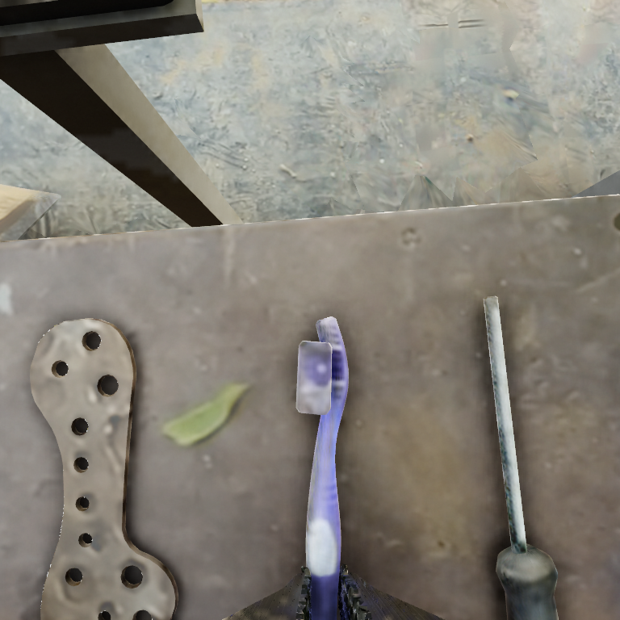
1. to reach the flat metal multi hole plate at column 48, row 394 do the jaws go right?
No
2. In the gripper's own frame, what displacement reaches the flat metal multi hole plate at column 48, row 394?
Left: 11.2 centimeters, then up: 6.8 centimeters, then forward: 1.9 centimeters
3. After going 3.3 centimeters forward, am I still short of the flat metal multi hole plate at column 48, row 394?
No
